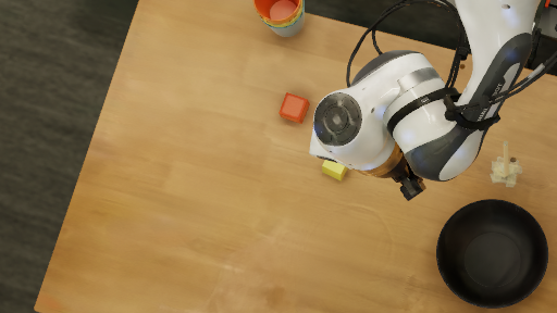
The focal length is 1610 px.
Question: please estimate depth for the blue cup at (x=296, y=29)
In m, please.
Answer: 2.6m

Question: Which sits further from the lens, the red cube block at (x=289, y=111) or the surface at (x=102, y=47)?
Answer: the surface at (x=102, y=47)

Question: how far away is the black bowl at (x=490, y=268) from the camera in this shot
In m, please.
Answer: 2.5m

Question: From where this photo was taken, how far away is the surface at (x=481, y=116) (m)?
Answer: 2.0m

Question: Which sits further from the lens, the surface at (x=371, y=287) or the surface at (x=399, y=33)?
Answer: the surface at (x=399, y=33)

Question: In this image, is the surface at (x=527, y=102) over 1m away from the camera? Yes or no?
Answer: yes

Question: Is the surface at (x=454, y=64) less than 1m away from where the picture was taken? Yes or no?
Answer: no

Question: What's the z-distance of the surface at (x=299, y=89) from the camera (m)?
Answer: 2.6m

